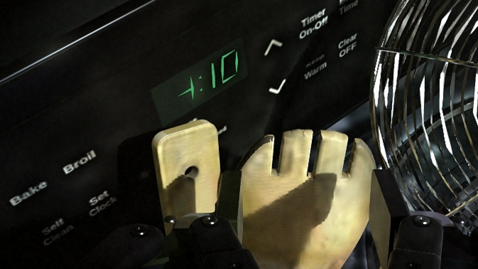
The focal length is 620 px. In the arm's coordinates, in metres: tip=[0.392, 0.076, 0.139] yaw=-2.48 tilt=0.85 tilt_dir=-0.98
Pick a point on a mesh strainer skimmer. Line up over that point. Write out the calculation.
Mesh strainer skimmer: pixel (375, 73)
Where the gripper would land: (293, 231)
Offset right in the image ≈ 0.033 m
Offset up in the image ≈ 0.064 m
Image right, in the arm's axes = (cos(yaw), sin(yaw)) = (cos(-2.48), sin(-2.48)) = (-0.789, -0.614)
Image up, in the arm's axes = (-sin(yaw), cos(yaw)) = (0.614, -0.789)
Move = offset right × image right + offset up × image up = 0.033 × (-0.789, -0.614) + 0.064 × (0.614, -0.789) = (0.013, -0.071) m
Goal = tip + move = (0.392, 0.076) + (0.013, -0.071) = (0.405, 0.005) m
Length of the move = √(0.013² + (-0.071)²) = 0.072 m
Lined up already (within 0.02 m)? 0.072 ≥ 0.02, so no
